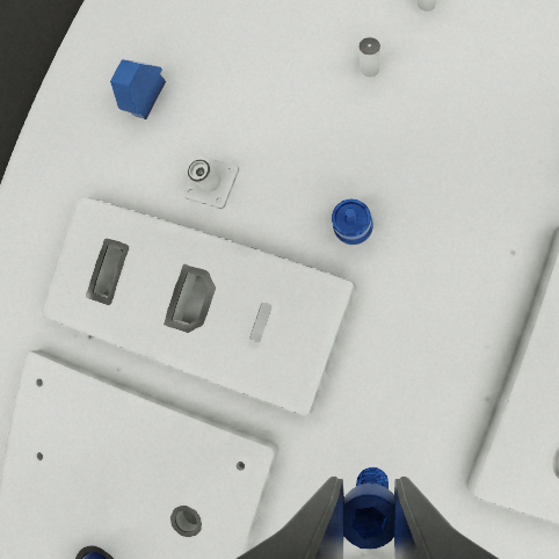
Input: Is it the spot at (469, 420) or the spot at (357, 530) that's farther from the camera?
Output: spot at (469, 420)
Input: Can you measure the small blue stepped cylinder at (353, 223) to the spot at (256, 145) in centimetres? Number only.
Output: 5
Input: The small blue stepped cylinder at (353, 223) is less than 9.9 centimetres from camera, true? (Y/N)
Output: N
Input: Quick one: depth of the spot at (229, 389) in centimetres? Number only.
Output: 21
